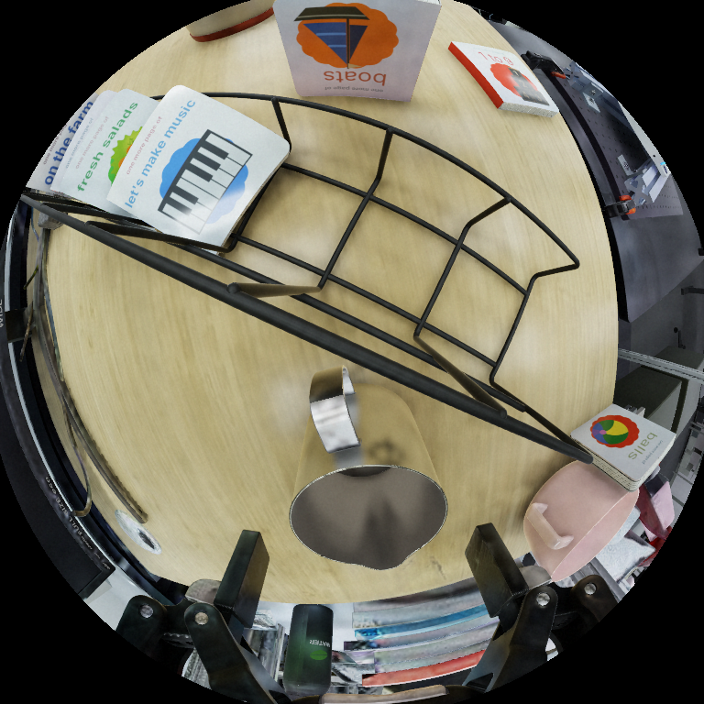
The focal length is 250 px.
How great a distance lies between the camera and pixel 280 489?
7.15 inches

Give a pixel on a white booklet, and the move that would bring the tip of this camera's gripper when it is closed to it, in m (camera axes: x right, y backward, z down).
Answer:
[496, 104], offset (0.121, -0.028, -0.296)

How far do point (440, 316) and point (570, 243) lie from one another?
150mm

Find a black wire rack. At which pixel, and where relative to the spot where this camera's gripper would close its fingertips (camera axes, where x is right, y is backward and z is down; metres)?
[98, 230], offset (-0.082, 0.050, -0.112)

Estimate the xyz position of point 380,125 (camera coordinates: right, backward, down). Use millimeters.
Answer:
(14, -87, -110)

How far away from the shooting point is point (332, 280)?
0.149 meters

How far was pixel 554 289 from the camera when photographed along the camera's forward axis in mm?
154

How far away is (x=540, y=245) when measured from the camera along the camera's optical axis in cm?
14.7

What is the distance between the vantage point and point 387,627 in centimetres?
20.5

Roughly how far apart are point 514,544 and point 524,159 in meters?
0.423

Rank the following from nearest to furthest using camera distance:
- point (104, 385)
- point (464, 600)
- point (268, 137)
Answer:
point (268, 137) → point (104, 385) → point (464, 600)

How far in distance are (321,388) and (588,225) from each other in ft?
0.905

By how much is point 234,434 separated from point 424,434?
0.144 m

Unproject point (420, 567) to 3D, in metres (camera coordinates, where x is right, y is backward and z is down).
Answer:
(0.079, -0.208, 0.249)

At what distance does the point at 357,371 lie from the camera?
0.537 feet

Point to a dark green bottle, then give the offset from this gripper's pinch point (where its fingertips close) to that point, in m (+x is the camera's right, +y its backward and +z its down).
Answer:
(316, 621), offset (-0.069, -0.166, 0.394)

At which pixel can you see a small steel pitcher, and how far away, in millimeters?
[356,459], 87 millimeters

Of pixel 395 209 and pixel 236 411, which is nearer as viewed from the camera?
pixel 395 209

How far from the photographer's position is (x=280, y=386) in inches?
6.49

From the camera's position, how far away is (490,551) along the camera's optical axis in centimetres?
6.1

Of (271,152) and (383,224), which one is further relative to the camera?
(383,224)
